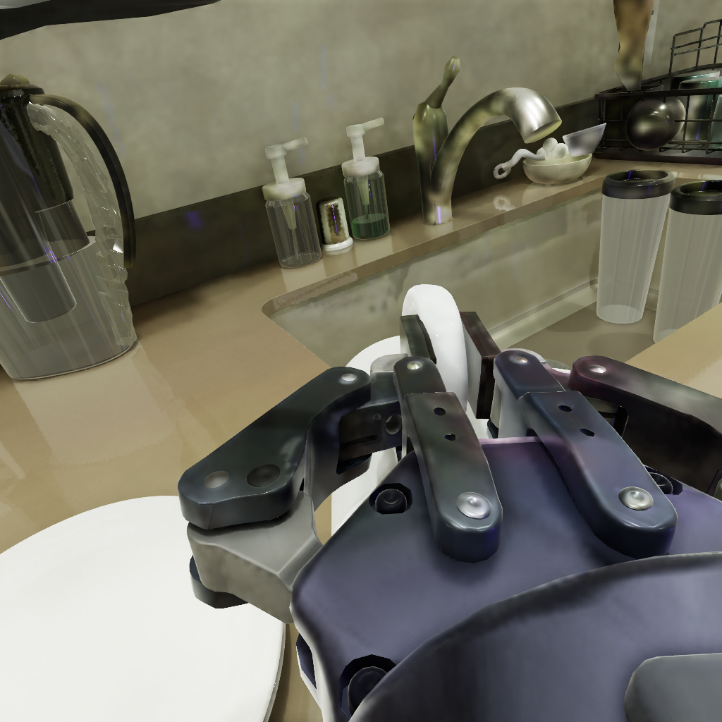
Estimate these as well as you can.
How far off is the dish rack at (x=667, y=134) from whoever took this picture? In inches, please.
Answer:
roughly 33.6 inches
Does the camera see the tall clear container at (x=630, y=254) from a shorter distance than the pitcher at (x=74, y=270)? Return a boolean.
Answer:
false
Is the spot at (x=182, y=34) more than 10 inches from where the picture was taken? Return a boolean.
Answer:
true
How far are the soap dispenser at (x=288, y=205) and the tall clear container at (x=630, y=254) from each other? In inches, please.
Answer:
roughly 21.7 inches
